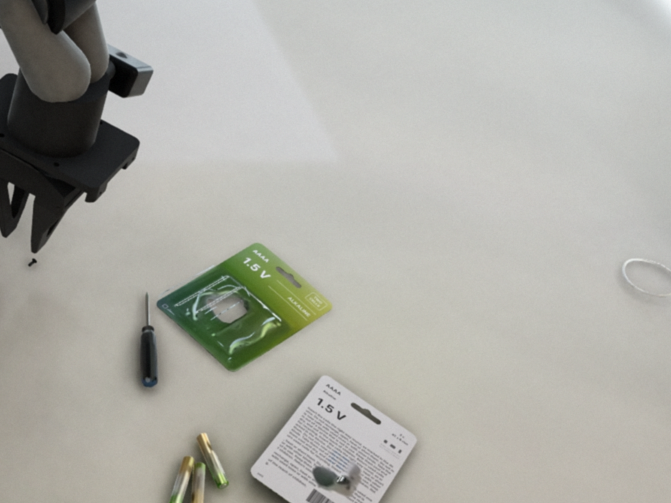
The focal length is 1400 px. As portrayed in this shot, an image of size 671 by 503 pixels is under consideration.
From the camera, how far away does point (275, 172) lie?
1.16m

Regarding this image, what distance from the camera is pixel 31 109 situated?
33.95 inches

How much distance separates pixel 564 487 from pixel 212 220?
0.34 metres

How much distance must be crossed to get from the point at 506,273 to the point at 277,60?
11.84 inches

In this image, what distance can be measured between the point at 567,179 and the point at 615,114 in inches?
5.95

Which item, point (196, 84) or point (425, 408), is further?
point (196, 84)

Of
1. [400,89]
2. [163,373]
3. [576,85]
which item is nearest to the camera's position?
[163,373]

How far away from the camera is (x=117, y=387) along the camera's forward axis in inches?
36.88

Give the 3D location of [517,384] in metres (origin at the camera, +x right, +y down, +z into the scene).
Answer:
(0.139, 0.102, 1.069)

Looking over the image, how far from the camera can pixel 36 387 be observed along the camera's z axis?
2.998ft

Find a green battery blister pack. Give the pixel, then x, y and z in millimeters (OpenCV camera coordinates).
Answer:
(311, 307), at (-18, 42, 1053)

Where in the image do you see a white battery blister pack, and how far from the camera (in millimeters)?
(298, 448), 933 millimeters

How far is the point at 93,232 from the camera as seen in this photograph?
3.406ft

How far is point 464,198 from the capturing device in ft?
4.01

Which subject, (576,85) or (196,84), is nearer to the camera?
(196,84)

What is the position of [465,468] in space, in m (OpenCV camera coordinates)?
(0.092, 0.153, 0.987)

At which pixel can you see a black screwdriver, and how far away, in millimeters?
[151, 364], 947 millimeters

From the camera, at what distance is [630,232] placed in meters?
1.27

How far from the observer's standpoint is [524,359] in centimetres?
109.2

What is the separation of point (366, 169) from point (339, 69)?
0.14m
